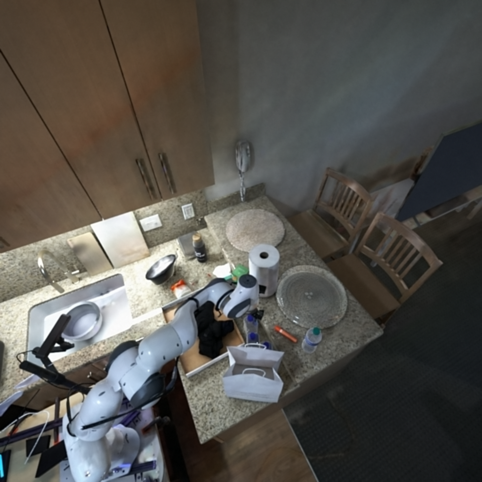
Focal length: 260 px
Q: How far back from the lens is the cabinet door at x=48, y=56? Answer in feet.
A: 2.4 feet.
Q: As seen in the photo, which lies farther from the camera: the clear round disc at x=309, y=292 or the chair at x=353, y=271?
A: The chair.
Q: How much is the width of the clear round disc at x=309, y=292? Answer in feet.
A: 1.1 feet.
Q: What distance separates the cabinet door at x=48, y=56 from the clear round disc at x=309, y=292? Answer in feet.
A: 4.5 feet.
